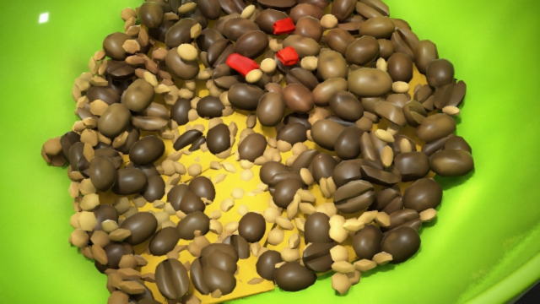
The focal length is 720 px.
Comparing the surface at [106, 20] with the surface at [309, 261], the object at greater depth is the surface at [106, 20].
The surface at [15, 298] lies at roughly 16.3 centimetres from the camera.
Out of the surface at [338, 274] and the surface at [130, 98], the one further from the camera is the surface at [130, 98].
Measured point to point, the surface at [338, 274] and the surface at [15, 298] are 7.5 centimetres apart.
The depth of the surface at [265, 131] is 20.3 centimetres.
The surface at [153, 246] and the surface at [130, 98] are 4.4 centimetres apart.
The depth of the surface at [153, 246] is 18.3 centimetres.
